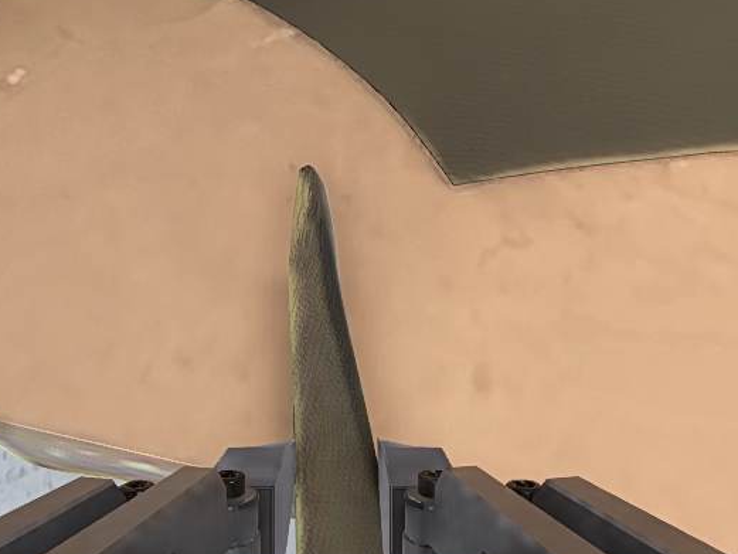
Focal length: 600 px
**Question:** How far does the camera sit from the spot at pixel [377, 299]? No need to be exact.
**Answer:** approximately 20cm

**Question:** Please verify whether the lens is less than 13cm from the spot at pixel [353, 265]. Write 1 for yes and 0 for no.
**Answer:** 0

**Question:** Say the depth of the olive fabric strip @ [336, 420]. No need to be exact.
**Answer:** approximately 15cm

